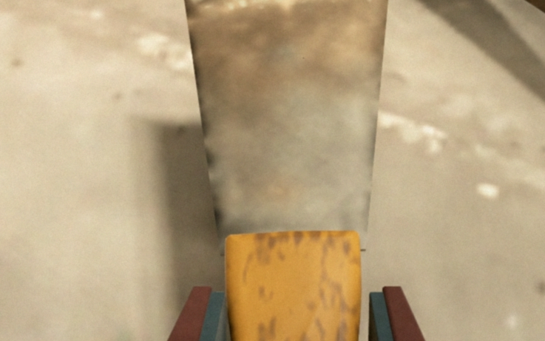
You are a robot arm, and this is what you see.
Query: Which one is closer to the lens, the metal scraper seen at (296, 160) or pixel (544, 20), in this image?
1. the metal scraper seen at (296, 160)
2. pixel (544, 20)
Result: 1
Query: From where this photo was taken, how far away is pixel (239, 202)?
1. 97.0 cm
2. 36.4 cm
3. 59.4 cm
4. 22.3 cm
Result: 4
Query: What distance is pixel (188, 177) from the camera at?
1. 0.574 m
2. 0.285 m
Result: 2
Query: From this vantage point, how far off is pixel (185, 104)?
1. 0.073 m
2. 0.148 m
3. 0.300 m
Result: 3
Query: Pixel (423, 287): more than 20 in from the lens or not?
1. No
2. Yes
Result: 1
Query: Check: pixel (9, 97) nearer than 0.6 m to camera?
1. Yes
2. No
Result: 1
